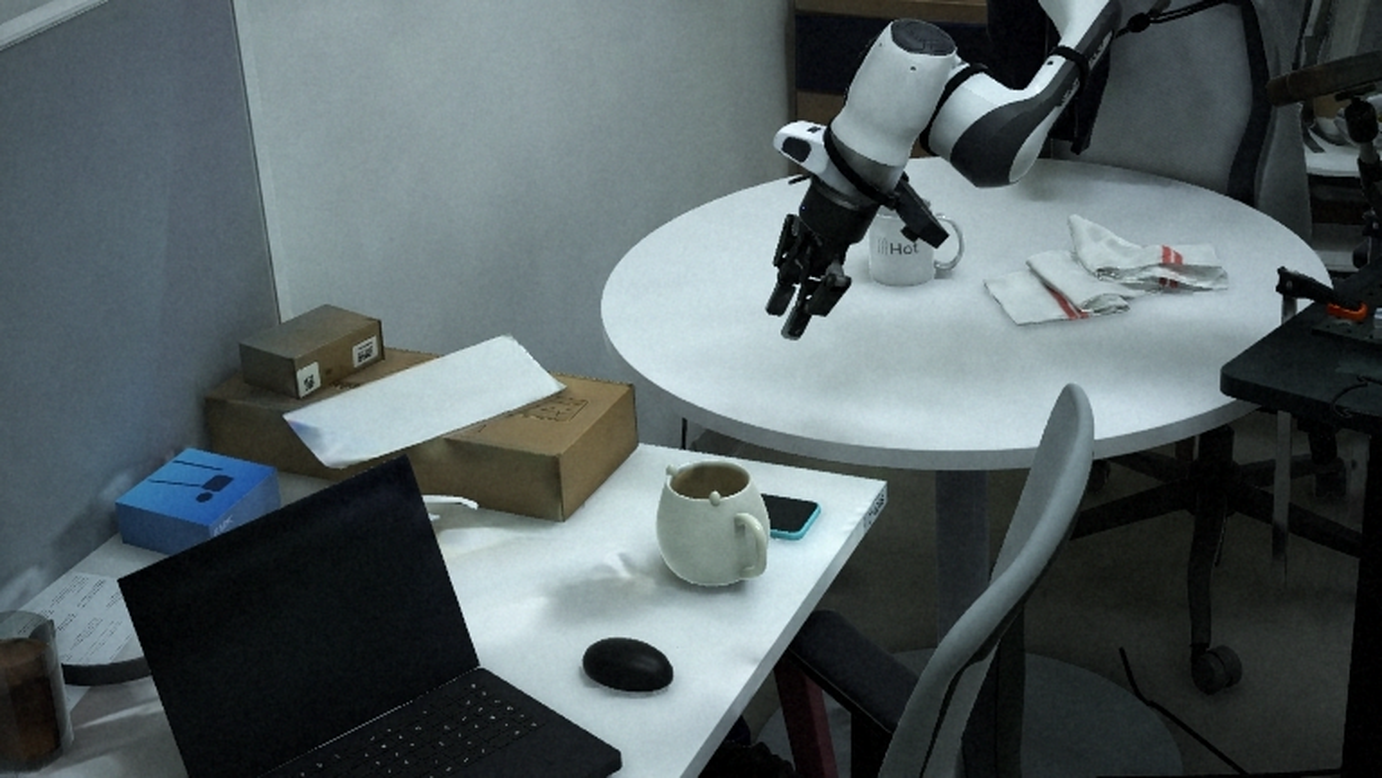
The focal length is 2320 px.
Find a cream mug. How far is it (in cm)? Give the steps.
Position in the image: (693, 544)
Edges: (712, 459), (712, 585)
Size in pixels = 585 - 459 = 126 px
Physical size ≈ 12.9 cm
Depth = focal length × physical size / size in pixels = 2320 × 12.9 / 126 = 237.5 cm
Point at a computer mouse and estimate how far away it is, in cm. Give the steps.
Position in the image: (612, 661)
Edges: (583, 653), (674, 676)
Size in pixels = √((674 - 583)² + (676 - 653)²) = 94 px
Physical size ≈ 9.0 cm
Depth = focal length × physical size / size in pixels = 2320 × 9.0 / 94 = 222.1 cm
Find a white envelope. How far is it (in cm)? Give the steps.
Position in the image: (333, 422)
Edges: (304, 444), (537, 362)
Size in pixels = √((537 - 304)² + (444 - 362)²) = 247 px
Physical size ≈ 27.9 cm
Depth = focal length × physical size / size in pixels = 2320 × 27.9 / 247 = 262.1 cm
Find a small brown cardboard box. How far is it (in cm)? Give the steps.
Position in the image: (303, 370)
Edges: (244, 381), (381, 321)
Size in pixels = √((381 - 244)² + (381 - 321)²) = 150 px
Physical size ≈ 16.7 cm
Depth = focal length × physical size / size in pixels = 2320 × 16.7 / 150 = 258.3 cm
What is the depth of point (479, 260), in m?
3.213
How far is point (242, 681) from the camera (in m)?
2.025
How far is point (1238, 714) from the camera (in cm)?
333.0
